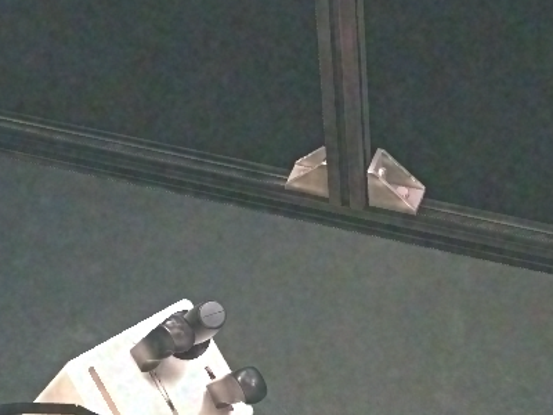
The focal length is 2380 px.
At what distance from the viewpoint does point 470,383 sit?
1.274 meters

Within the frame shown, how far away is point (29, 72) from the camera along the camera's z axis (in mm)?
1391

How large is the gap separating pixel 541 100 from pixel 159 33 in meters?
0.219

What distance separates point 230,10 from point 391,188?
0.135m

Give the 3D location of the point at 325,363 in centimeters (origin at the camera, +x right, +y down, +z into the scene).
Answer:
(2.7, 8.4, 129.0)

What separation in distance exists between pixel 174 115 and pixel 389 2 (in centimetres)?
17.9

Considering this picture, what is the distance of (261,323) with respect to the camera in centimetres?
131.3

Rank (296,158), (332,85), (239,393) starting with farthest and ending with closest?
(296,158) > (332,85) > (239,393)

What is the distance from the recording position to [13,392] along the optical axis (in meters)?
1.290

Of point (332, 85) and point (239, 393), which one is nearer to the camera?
point (239, 393)

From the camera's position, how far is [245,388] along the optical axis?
3.557 ft

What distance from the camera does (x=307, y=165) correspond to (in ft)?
4.460

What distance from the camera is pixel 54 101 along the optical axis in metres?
1.409

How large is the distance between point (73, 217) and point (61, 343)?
0.312ft

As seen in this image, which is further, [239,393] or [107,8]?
[107,8]

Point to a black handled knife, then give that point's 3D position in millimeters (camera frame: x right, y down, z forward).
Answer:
(228, 393), at (-22, 86, 1105)

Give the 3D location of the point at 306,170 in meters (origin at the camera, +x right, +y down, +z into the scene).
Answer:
(0.017, -0.021, 1.353)

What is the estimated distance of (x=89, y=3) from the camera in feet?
4.369
